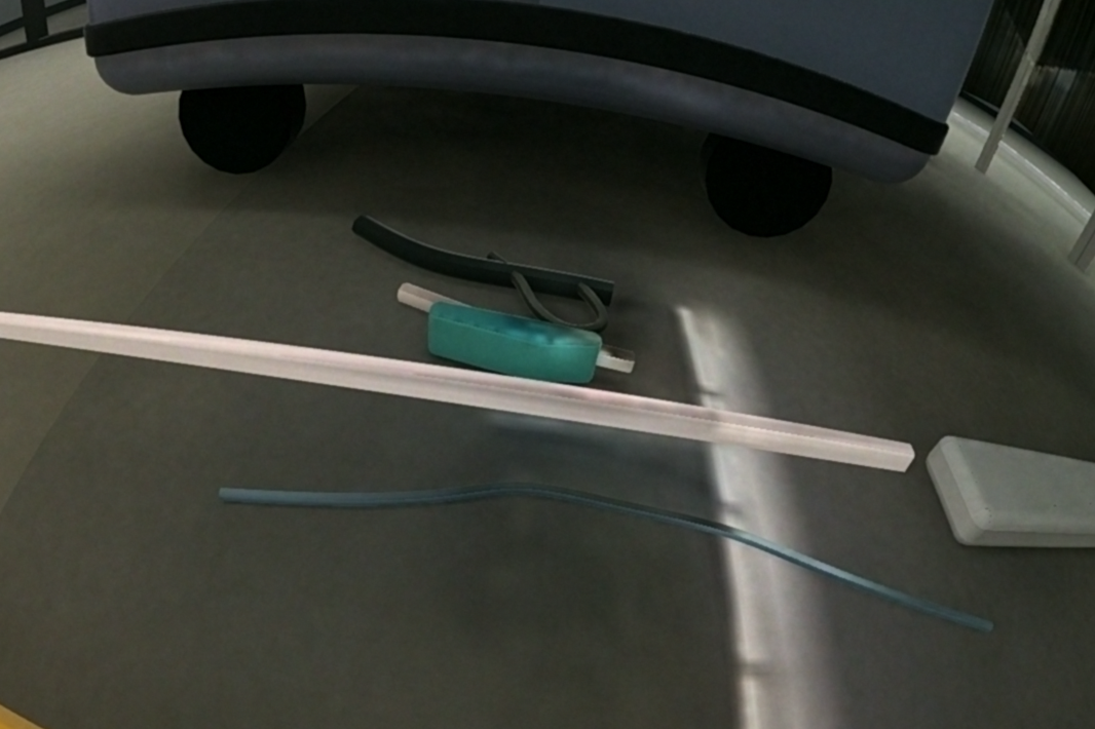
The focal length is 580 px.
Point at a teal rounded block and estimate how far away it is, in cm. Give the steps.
Position in the image: (535, 345)
Endpoints: (428, 327), (631, 370)
Apparent span = √((631 - 428)² + (370 - 327)²) = 208 px
Actual span ≈ 11.2 cm
Distance from the camera = focal length · actual span / apparent span = 580 · 11.2 / 208 = 31.2 cm
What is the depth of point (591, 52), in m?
0.322
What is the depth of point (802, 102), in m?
0.331
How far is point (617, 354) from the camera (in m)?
0.307
